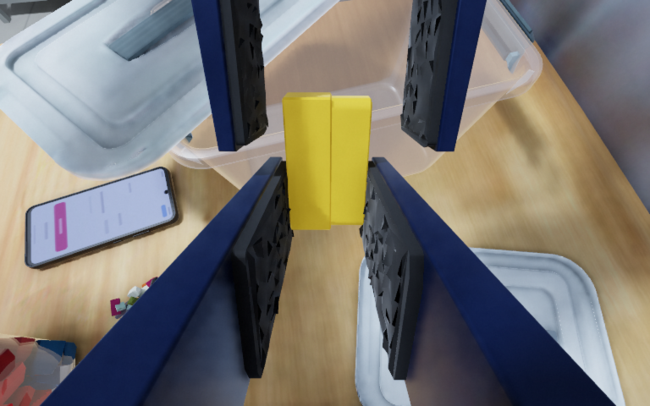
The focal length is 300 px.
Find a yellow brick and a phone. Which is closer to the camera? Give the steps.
Yellow brick: pixel (321, 191), depth ≈ 8.1 cm
Phone: pixel (47, 245), depth ≈ 33.7 cm
Depths: 8.1 < 33.7
Closer: yellow brick
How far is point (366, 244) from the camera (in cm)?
7.9
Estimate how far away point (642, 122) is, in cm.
35.6
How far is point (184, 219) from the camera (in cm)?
36.0
